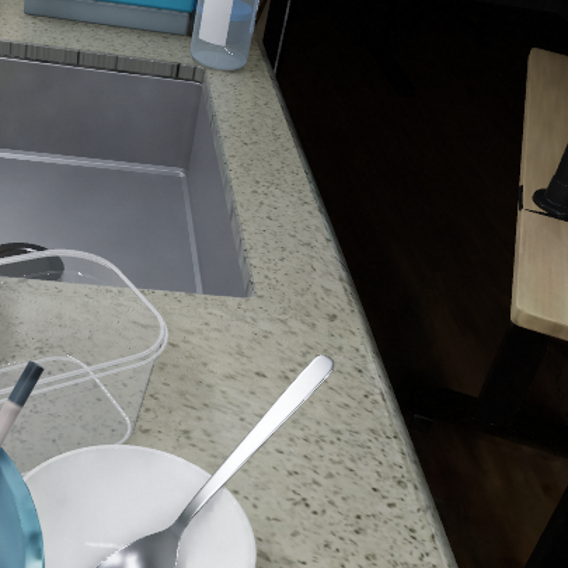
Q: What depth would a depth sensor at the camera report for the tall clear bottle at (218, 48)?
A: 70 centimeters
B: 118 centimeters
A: B
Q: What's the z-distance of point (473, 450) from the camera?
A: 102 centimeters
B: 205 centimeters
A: B
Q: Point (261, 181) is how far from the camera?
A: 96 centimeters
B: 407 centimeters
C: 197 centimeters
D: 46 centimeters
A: A
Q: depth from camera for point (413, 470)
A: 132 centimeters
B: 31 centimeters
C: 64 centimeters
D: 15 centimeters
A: C
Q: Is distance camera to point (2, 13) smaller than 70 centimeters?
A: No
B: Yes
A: A
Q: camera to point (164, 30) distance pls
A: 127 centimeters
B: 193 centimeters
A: A
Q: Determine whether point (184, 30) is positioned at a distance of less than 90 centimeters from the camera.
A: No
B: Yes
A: A
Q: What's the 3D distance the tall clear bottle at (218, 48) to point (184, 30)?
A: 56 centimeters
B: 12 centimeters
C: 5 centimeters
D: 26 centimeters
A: B
